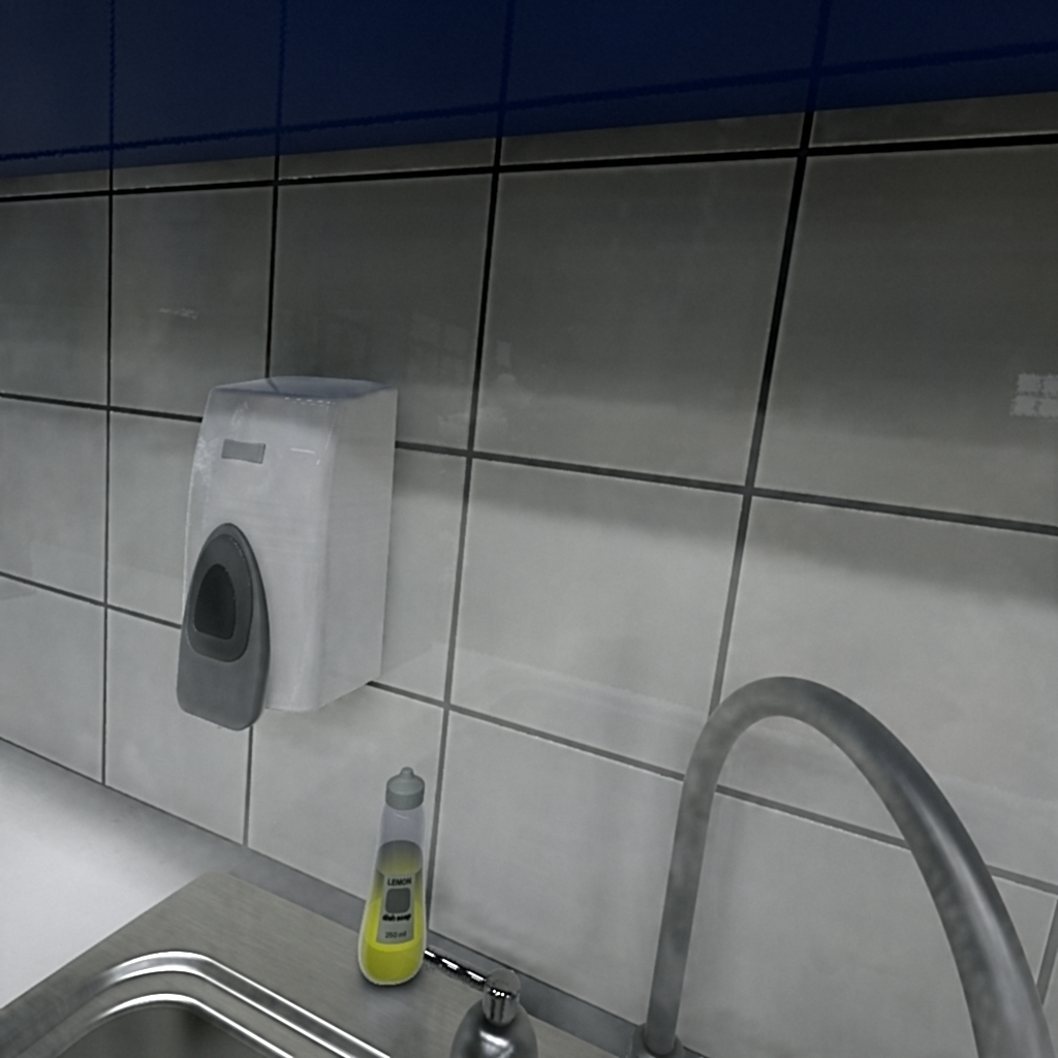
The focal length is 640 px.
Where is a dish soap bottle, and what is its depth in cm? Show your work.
Position in the image: (402, 868)
Endpoints: (392, 807), (392, 984)
Size in pixels = 984 − 807 = 177 px
Real size ≈ 13.3 cm
Depth = focal length × real size ÷ size in pixels = 640 × 13.3 ÷ 177 = 48.1 cm
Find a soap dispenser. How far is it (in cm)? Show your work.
Position in the image: (230, 625)
Endpoints: (218, 728), (235, 525)
Size in pixels = √((235 − 218)² + (728 − 525)²) = 204 px
Real size ≈ 14.3 cm
Depth = focal length × real size ÷ size in pixels = 640 × 14.3 ÷ 204 = 44.9 cm
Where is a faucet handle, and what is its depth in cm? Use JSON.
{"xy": [501, 979], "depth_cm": 41.4}
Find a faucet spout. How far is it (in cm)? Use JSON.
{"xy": [928, 836], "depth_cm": 19.3}
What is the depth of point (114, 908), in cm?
52.7
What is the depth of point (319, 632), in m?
0.451
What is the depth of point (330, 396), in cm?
44.3
